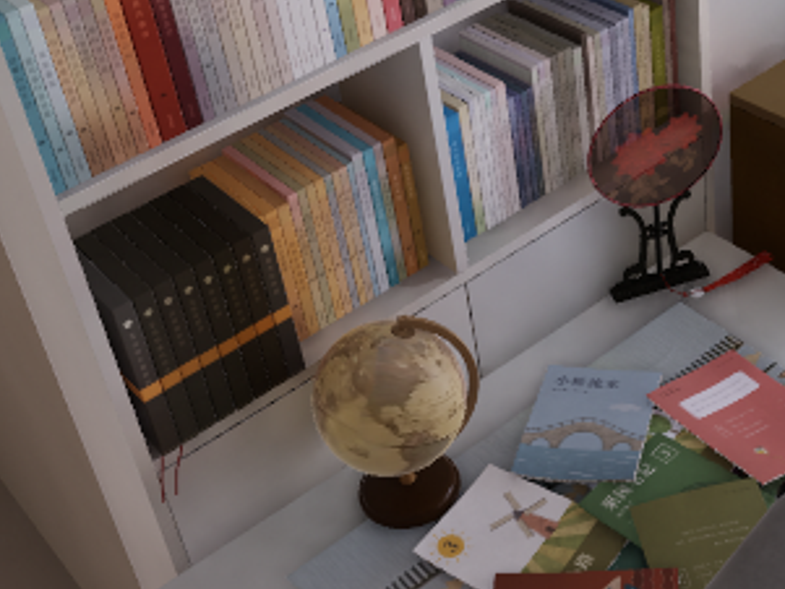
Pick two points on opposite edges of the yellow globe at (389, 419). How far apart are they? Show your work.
True size ≈ 18.4 cm
Opposite edges: (313, 405), (458, 432)
Size in the image = √((458 - 313)² + (432 - 405)²) = 147 px
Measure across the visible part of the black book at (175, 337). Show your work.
True size ≈ 25.2 cm
Opposite edges: (116, 227), (213, 407)
Size in the image = √((213 - 116)² + (407 - 227)²) = 204 px
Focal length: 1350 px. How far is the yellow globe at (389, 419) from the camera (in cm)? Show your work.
Distance = focal length × true size / size in the image = 1350 × 18.4 / 147 = 169.0 cm
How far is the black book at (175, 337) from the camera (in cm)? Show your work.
Distance = focal length × true size / size in the image = 1350 × 25.2 / 204 = 166.8 cm
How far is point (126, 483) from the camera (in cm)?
173.4
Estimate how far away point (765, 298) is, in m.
2.054
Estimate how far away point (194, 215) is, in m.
1.659
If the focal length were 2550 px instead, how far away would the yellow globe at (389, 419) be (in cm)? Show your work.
Distance = focal length × true size / size in the image = 2550 × 18.4 / 147 = 319.2 cm
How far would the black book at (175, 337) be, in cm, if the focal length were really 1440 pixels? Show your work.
Distance = focal length × true size / size in the image = 1440 × 25.2 / 204 = 177.9 cm
